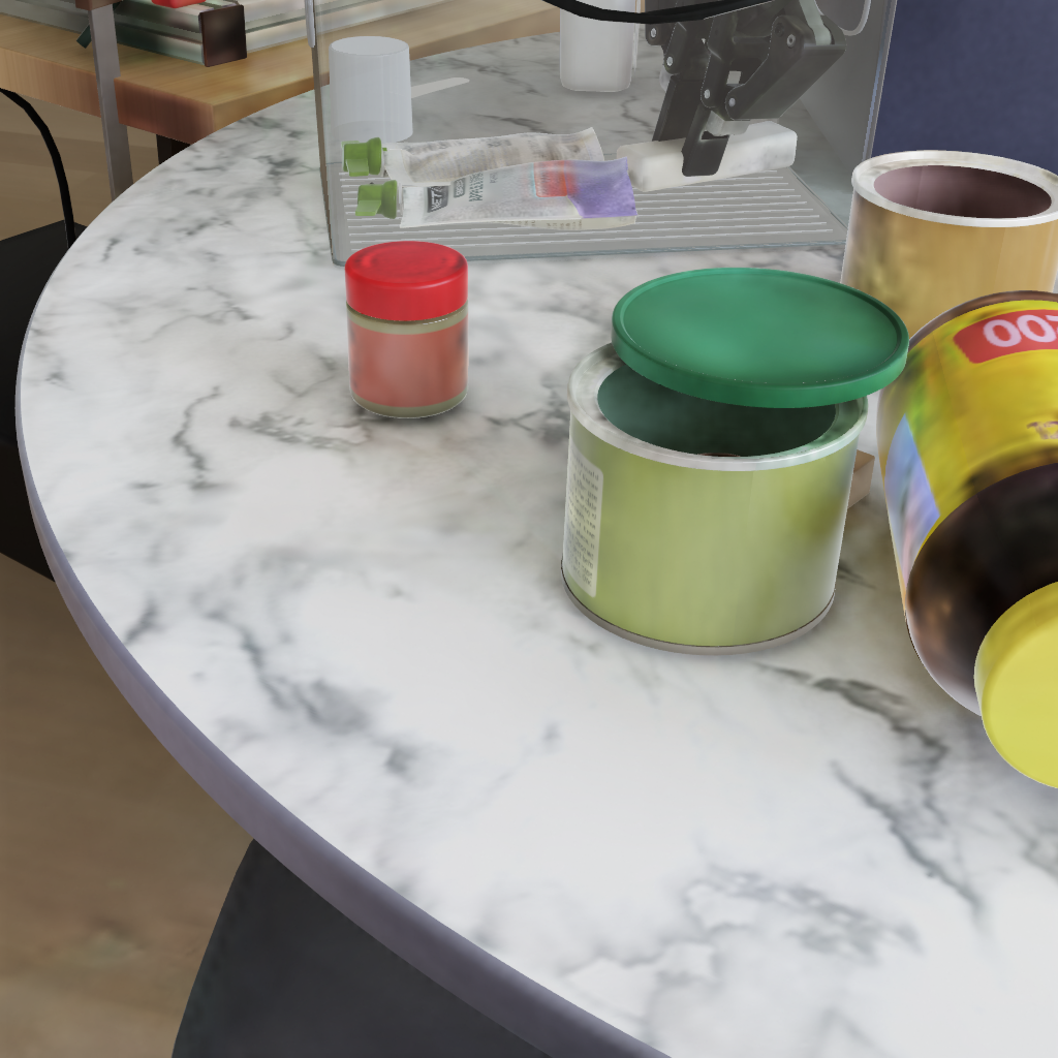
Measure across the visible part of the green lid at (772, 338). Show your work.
Actual span ≈ 8.6 cm
Edge pixels: (611, 327), (908, 348)
Apparent span = sqrt((908 - 611)^2 + (348 - 327)^2) = 298 px
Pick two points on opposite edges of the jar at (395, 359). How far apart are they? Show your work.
Actual span ≈ 4.3 cm
Edge pixels: (348, 360), (467, 358)
Apparent span = sqrt((467 - 348)^2 + (360 - 358)^2) = 119 px
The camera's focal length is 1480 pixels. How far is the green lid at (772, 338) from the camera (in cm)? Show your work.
Distance from the camera = focal length * actual span / apparent span = 1480 * 8.6 / 298 = 42.7 cm
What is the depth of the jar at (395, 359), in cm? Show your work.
Distance from the camera = focal length * actual span / apparent span = 1480 * 4.3 / 119 = 53.5 cm
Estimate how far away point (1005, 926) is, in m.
0.334
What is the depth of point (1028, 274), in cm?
56.0
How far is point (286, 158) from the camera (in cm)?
79.1
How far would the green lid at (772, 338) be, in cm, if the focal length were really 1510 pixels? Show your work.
Distance from the camera = focal length * actual span / apparent span = 1510 * 8.6 / 298 = 43.6 cm
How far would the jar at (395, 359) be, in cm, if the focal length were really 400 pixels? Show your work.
Distance from the camera = focal length * actual span / apparent span = 400 * 4.3 / 119 = 14.5 cm
